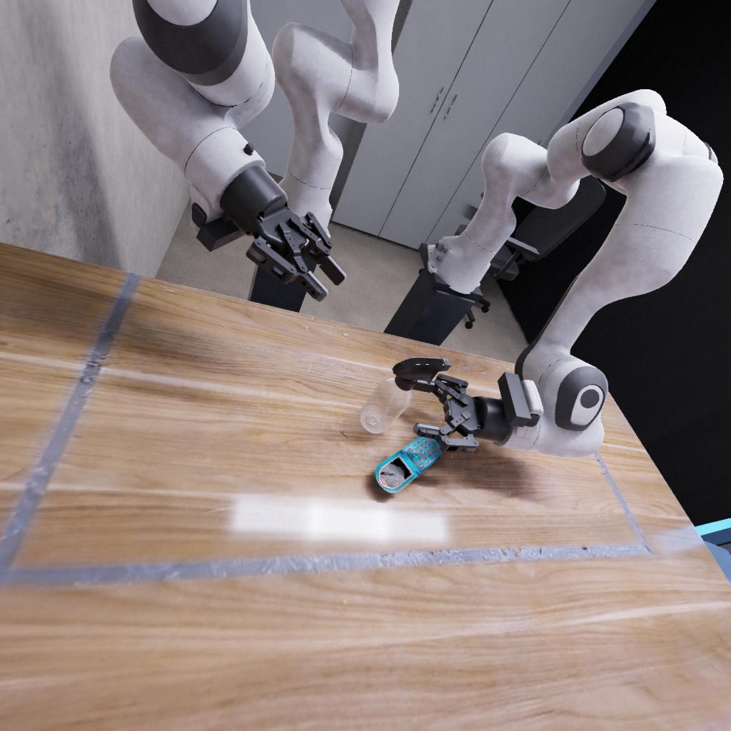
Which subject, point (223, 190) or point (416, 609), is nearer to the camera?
point (223, 190)

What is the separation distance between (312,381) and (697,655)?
827mm

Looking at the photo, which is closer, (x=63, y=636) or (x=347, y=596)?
(x=63, y=636)

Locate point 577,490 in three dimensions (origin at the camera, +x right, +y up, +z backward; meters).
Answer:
(0.451, -0.266, -0.765)

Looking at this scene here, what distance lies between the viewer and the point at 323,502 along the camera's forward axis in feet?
1.738

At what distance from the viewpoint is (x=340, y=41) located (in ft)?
2.128

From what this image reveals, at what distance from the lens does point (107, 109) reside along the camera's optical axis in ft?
3.124

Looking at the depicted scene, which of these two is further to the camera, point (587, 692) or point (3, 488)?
point (587, 692)

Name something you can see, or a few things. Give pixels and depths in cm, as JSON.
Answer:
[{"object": "black spray cap", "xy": [405, 367], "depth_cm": 52.6}, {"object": "blue phone", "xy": [416, 464], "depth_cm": 61.5}, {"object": "clear dispenser bottle", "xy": [389, 405], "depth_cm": 57.3}]

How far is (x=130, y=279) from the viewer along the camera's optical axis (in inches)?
25.23

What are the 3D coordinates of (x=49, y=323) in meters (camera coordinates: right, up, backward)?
(-0.467, 0.062, -0.532)

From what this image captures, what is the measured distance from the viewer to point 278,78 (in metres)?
0.651

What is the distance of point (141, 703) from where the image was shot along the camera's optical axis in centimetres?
34.0

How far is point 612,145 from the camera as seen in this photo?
540 mm

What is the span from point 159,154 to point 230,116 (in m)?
1.381

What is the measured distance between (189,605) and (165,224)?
6.186 ft

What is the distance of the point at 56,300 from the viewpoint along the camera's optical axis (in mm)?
559

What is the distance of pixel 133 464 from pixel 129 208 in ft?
3.826
